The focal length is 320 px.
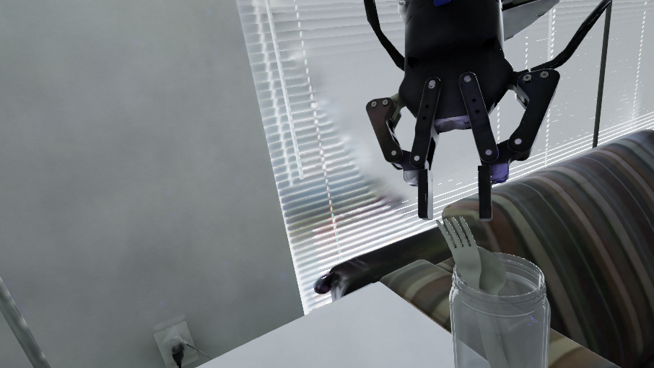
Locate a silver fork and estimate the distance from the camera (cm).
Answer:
(467, 253), 26.7 cm

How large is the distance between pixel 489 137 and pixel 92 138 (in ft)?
2.306

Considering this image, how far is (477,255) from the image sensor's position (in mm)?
264

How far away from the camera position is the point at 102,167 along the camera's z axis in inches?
25.63

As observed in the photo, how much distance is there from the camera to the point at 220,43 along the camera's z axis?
27.79 inches

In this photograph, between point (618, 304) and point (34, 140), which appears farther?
point (34, 140)

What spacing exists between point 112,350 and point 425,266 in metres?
0.703

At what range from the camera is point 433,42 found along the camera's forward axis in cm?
23.7

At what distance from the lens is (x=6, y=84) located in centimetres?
57.1

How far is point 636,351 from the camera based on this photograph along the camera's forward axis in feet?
1.730

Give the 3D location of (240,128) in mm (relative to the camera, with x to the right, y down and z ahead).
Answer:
(-200, -128, 753)

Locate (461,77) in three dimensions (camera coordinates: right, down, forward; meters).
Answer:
(0.099, -0.078, 0.237)

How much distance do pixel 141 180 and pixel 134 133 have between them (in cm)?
9.7

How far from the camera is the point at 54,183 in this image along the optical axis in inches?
24.49

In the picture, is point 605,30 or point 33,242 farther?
point 605,30

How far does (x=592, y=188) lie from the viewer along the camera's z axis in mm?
600

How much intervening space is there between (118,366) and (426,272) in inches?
28.11

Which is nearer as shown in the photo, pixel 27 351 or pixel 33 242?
pixel 27 351
